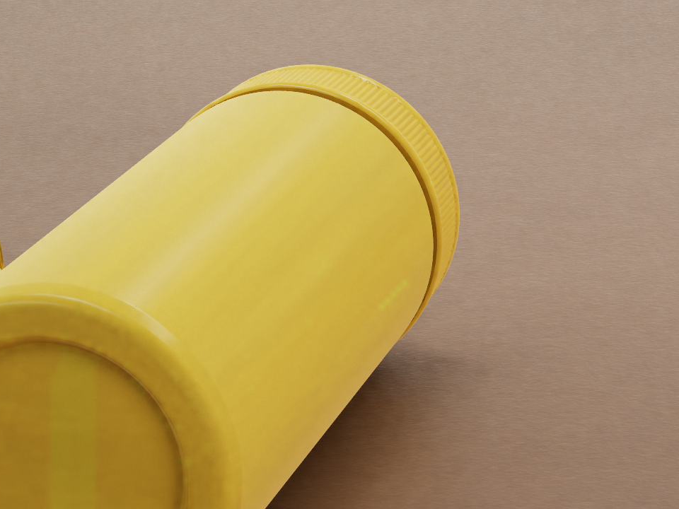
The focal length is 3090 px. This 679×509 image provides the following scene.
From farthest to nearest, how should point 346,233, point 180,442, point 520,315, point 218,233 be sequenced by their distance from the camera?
point 520,315 > point 346,233 > point 218,233 > point 180,442

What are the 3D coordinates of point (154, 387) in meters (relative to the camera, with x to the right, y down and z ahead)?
(-0.029, 0.021, 0.490)

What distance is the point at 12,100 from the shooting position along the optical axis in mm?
908

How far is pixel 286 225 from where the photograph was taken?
552mm

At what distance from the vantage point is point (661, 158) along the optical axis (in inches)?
31.66

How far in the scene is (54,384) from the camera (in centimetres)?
49.7

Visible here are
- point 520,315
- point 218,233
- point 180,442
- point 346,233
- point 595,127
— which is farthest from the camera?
point 595,127

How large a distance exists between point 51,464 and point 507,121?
14.59 inches

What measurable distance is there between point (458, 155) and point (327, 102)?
204mm

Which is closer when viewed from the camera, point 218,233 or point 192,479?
point 192,479

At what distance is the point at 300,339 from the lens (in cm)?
53.2

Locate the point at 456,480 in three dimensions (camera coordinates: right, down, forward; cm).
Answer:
(2.2, 4.2, 57.7)

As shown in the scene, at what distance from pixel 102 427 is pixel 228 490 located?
0.076ft

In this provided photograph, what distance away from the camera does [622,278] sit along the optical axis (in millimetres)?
700

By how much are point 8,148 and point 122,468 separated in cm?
36.2

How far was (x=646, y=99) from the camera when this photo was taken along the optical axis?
0.871 metres

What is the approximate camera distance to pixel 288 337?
527 millimetres

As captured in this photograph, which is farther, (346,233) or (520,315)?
(520,315)

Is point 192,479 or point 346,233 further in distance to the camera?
point 346,233

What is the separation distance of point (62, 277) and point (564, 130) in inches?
14.14

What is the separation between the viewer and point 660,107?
2.823 feet

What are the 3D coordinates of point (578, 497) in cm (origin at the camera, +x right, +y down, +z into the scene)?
(4.4, 4.4, 56.5)

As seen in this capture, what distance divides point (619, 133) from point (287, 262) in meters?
0.304
